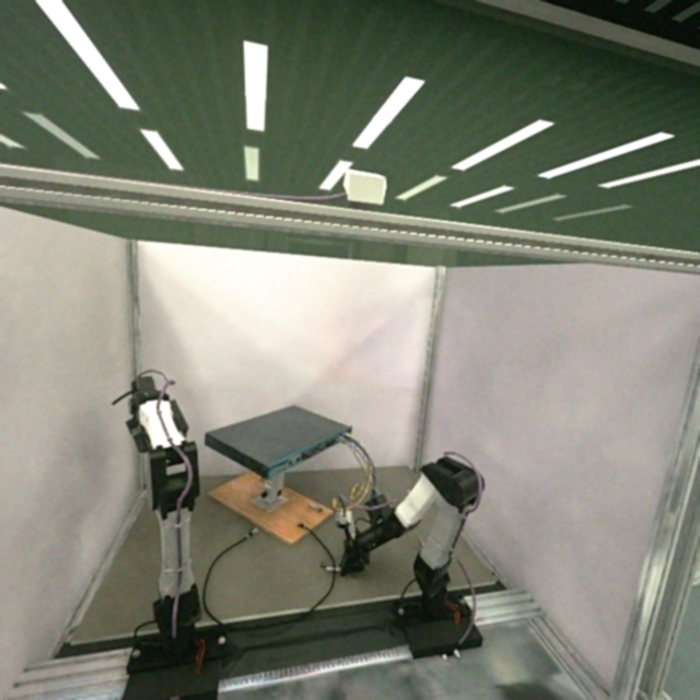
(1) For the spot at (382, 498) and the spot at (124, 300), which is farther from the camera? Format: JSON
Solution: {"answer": "spot at (124, 300)"}
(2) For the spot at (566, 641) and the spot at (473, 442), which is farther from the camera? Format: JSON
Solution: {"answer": "spot at (473, 442)"}
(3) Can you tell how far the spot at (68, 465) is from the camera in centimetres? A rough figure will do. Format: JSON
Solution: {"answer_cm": 95}
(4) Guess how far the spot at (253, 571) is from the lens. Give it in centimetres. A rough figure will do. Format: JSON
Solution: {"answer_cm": 108}
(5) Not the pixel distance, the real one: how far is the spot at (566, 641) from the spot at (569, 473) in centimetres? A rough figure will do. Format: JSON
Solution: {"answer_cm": 43}
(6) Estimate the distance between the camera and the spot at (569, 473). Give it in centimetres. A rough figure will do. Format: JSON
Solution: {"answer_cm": 95}
